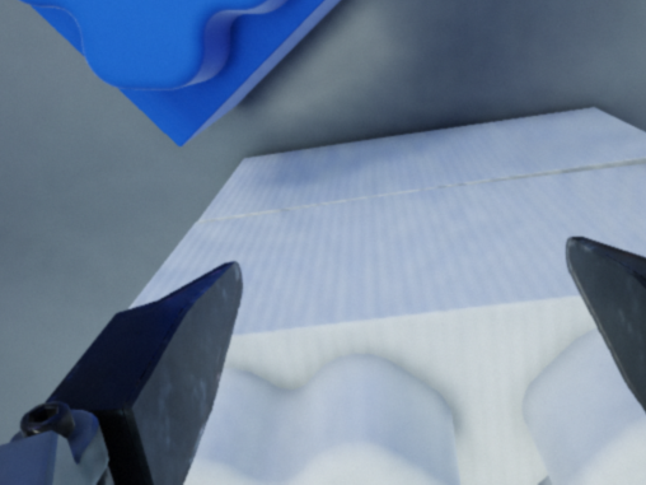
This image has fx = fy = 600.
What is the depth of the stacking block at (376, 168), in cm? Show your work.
Real size ≈ 29.6 cm
Edge pixels: (221, 189), (644, 132)
Apparent size = √((644 − 221)² + (189 − 132)²) = 427 px
Depth = focal length × real size / apparent size = 600 × 29.6 / 427 = 41.6 cm
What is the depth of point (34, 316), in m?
0.569
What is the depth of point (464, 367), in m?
0.232
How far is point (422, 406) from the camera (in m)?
0.220
